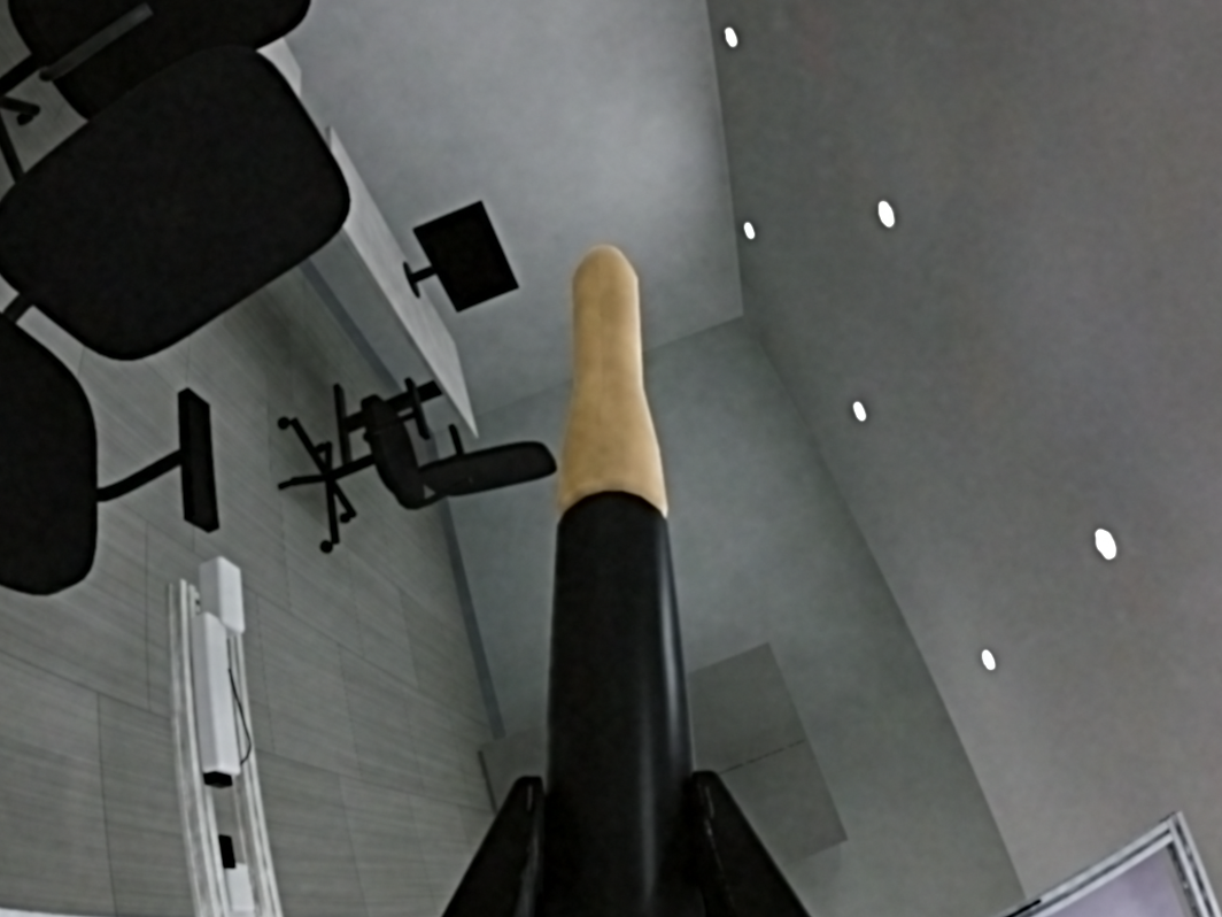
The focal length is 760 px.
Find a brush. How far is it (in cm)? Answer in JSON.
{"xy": [646, 895], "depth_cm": 7.8}
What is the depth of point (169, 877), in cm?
146.1
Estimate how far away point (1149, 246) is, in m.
1.398
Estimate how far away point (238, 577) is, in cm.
94.1
